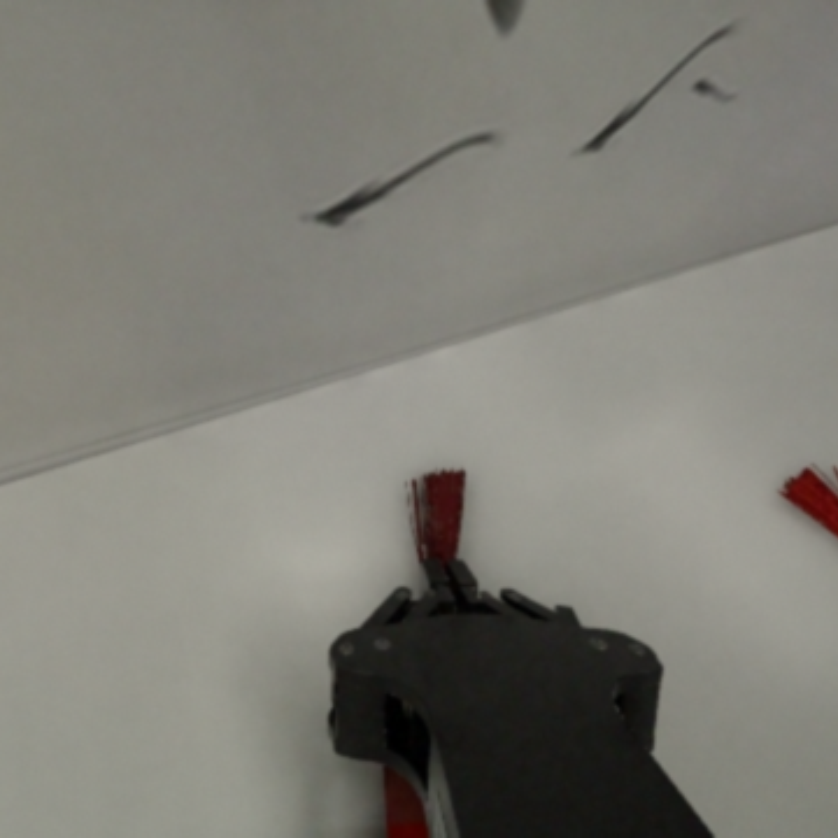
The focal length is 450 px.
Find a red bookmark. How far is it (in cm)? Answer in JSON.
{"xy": [438, 531], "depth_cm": 19.5}
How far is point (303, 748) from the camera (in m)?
0.160
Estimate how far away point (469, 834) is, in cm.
7.3
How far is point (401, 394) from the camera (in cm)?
24.6
